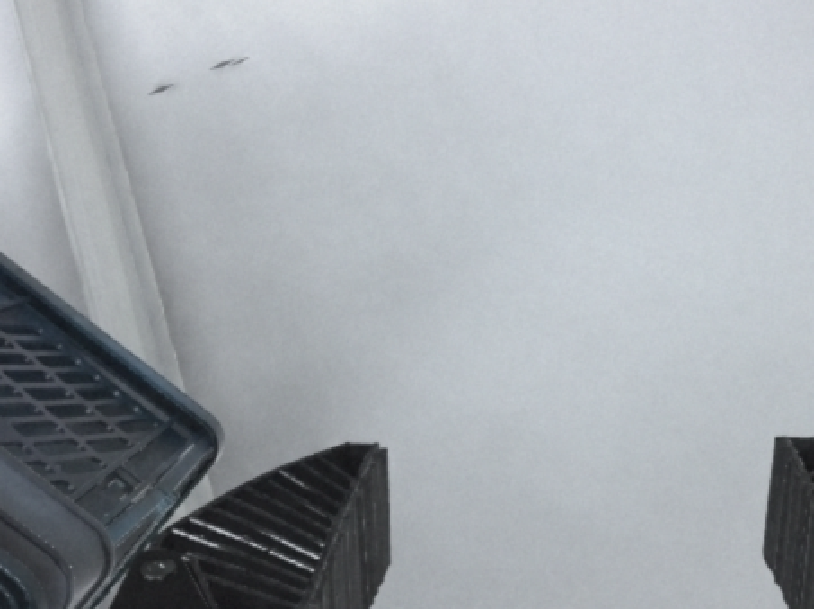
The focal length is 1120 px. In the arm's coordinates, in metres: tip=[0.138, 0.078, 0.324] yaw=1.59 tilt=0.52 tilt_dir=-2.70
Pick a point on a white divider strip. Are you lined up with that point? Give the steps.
White divider strip: pixel (54, 87)
Going straight down, the gripper lands at: (709, 444)
Error right in the image ≈ -0.318 m
Error up in the image ≈ 0.174 m
Image right, in the arm's axes = (cos(yaw), sin(yaw)) = (cos(1.59), sin(1.59)) = (-0.019, 1.000)
Image up, in the arm's axes = (-sin(yaw), cos(yaw)) = (-1.000, -0.019)
Move = error right * image right + error up * image up = -0.318 * (-0.019, 1.000) + 0.174 * (-1.000, -0.019) = (-0.168, -0.321) m
Goal = tip + move = (0.138, 0.078) + (-0.168, -0.321) = (-0.030, -0.243) m
Distance to move = sqrt((-0.168)^2 + (-0.321)^2) = 0.362 m
Lined up (within 0.02 m)? 0.362 >= 0.02, so no
